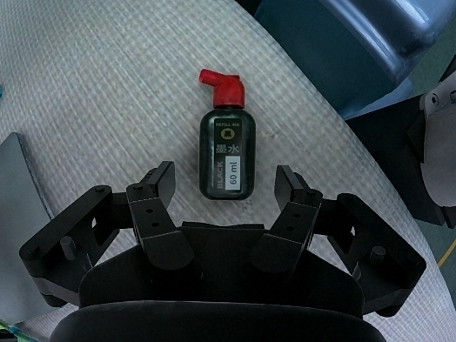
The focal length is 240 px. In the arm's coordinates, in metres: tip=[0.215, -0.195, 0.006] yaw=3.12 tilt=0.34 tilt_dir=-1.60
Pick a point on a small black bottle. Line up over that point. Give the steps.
Small black bottle: at (216, 180)
Where the gripper would land: (225, 173)
Offset right in the image ~ -0.007 m
Offset up in the image ~ -0.006 m
Image right, in the arm's axes = (cos(yaw), sin(yaw)) = (cos(3.12), sin(3.12)) = (-1.000, 0.022)
Image up, in the arm's axes = (-sin(yaw), cos(yaw)) = (-0.022, -1.000)
Move = offset right * image right + offset up * image up = -0.007 * (-1.000, 0.022) + (-0.006) * (-0.022, -1.000) = (0.007, 0.006) m
Target = tip + move = (0.215, -0.195) + (0.007, 0.006) = (0.222, -0.189) m
Length of the move = sqrt(0.007**2 + 0.006**2) = 0.009 m
Lined up already (within 0.02 m)? 0.009 < 0.02, so yes
